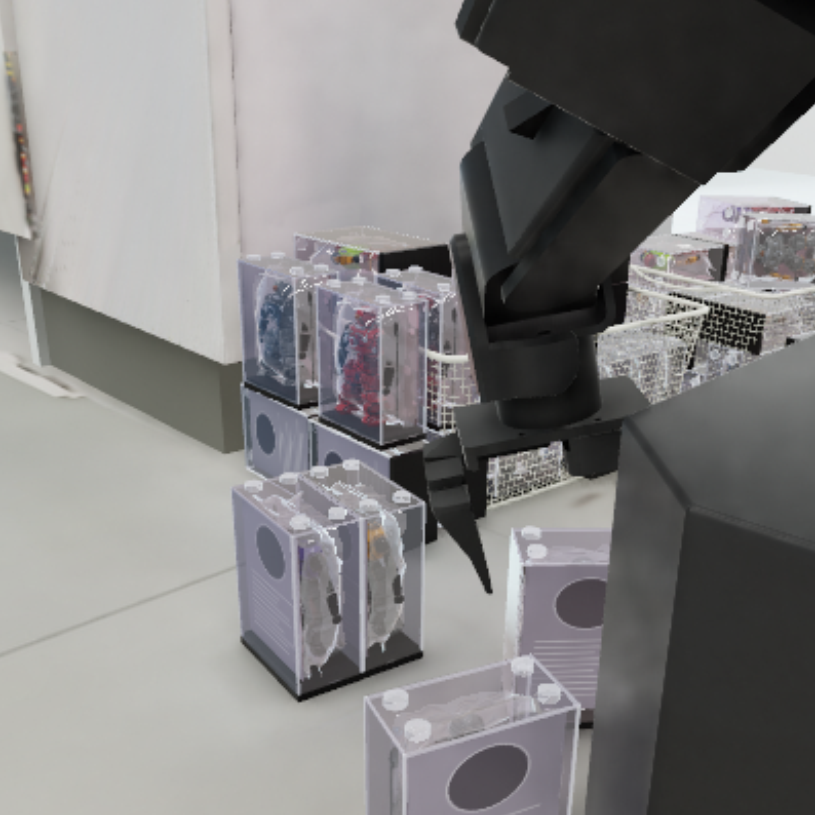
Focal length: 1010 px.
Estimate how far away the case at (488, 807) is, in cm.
46.3
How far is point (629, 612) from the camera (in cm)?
38.6
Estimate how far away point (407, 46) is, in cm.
95.6
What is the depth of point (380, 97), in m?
0.952
